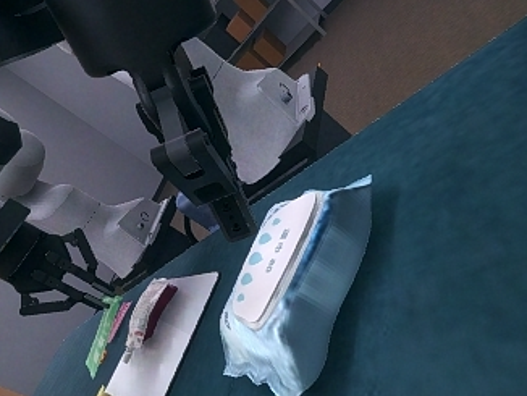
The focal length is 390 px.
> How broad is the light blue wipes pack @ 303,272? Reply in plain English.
It measures about 0.092 meters.
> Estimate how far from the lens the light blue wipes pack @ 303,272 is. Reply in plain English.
Around 0.294 meters.
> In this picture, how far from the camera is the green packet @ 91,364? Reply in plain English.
0.526 meters from the camera.
